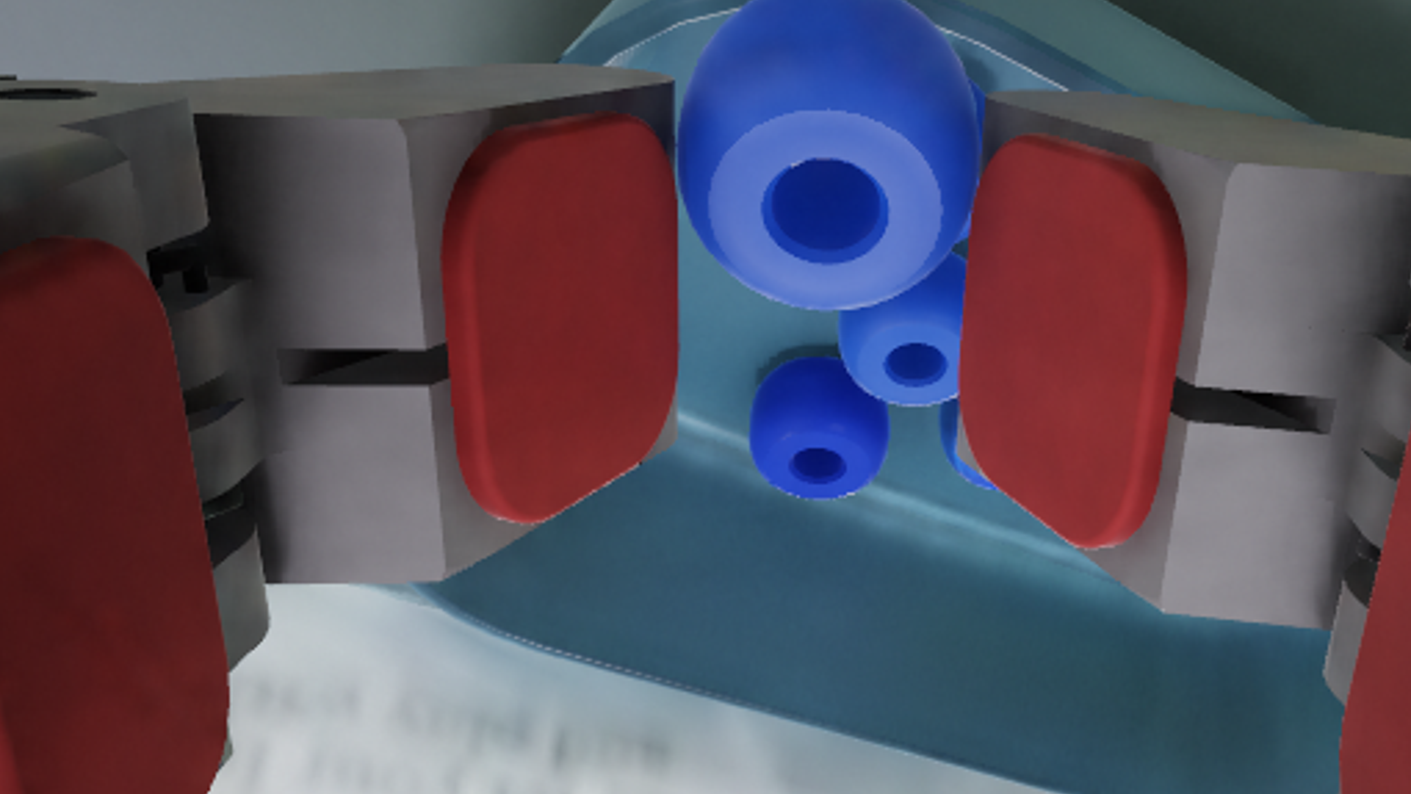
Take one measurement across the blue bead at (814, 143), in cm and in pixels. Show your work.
Physical size ≈ 2.7 cm
Endpoints: (675, 143), (978, 143)
Size in pixels = 978 - 675 = 303 px
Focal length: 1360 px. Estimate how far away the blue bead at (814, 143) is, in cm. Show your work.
Depth = focal length × physical size / size in pixels = 1360 × 2.7 / 303 = 12.1 cm
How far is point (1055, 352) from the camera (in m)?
0.11
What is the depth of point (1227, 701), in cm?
33.8
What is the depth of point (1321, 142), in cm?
10.5
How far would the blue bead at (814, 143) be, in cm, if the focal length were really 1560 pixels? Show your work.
Depth = focal length × physical size / size in pixels = 1560 × 2.7 / 303 = 13.9 cm
